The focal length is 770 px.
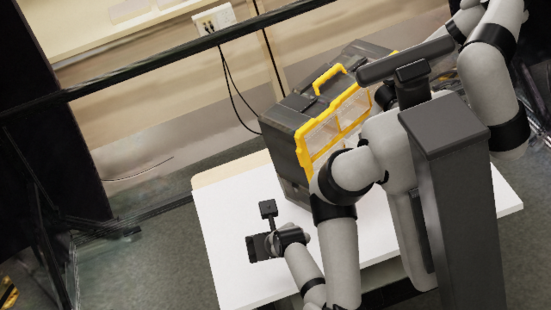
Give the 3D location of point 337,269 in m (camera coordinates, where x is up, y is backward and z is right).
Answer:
(-0.218, -1.455, 0.117)

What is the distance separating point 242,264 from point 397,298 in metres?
0.697

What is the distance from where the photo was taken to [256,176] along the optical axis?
2.264 m

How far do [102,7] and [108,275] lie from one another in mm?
1121

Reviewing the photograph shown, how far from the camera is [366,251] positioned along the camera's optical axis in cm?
192.9

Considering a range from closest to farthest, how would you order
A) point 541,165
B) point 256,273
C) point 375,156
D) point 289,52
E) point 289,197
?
point 375,156 → point 256,273 → point 289,197 → point 541,165 → point 289,52

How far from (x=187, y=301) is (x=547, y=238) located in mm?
1269

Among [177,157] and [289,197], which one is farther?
[177,157]

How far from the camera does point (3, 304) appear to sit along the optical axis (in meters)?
3.021

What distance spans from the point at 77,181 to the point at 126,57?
0.541 m

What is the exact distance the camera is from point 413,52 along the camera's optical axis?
4.312 ft

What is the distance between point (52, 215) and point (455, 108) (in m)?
2.165

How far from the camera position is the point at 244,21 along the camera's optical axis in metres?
2.816

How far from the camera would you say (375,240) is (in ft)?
6.387

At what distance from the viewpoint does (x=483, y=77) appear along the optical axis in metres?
1.331

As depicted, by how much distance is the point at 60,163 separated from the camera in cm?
307.5

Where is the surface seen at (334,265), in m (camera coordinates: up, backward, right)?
(-0.210, -1.458, 0.112)

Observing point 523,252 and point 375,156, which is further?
point 523,252

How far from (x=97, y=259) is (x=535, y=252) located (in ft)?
5.452

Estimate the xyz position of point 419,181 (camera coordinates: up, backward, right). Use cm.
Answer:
(-4.6, -133.6, 25.1)

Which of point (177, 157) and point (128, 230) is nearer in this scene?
point (128, 230)

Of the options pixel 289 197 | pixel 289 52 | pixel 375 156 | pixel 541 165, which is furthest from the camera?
pixel 289 52

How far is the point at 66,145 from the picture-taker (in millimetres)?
2998
